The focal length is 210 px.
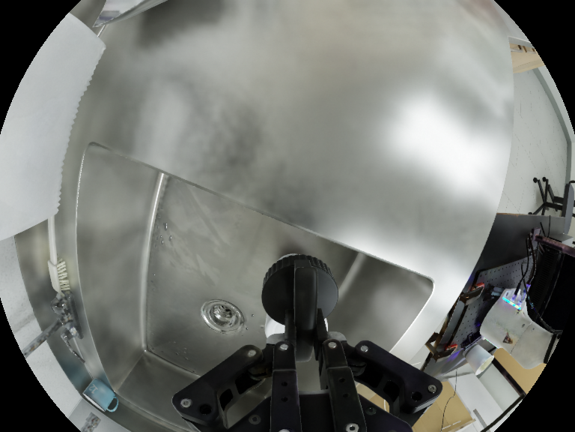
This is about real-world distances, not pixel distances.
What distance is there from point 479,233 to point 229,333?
2.176ft

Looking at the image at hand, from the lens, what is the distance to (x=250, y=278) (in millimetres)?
498

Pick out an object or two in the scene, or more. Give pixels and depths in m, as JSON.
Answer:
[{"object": "paper cup", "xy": [473, 356], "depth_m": 0.363}, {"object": "faucet", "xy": [70, 302], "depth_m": 0.230}, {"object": "black lid", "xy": [287, 278], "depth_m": 0.164}, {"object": "white dish brush", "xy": [64, 276], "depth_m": 0.224}]

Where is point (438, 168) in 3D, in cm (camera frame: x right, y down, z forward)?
(18.2, -5.7, 19.8)

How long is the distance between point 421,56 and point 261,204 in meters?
0.279

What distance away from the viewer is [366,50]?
171 mm

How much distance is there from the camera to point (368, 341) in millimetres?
101

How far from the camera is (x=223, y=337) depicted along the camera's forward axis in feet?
1.796

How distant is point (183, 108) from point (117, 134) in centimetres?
10.6

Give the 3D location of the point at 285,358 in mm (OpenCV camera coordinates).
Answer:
(-1, 76, 92)

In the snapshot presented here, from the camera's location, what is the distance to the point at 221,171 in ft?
0.655

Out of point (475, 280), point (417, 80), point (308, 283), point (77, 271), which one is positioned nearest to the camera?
point (308, 283)

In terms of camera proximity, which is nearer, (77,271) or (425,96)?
(425,96)

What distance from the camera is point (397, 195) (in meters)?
0.205

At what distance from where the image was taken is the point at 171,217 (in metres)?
0.461

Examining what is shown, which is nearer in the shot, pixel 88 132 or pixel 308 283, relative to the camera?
pixel 308 283

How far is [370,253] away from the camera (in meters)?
0.218

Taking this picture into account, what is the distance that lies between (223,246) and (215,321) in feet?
0.877
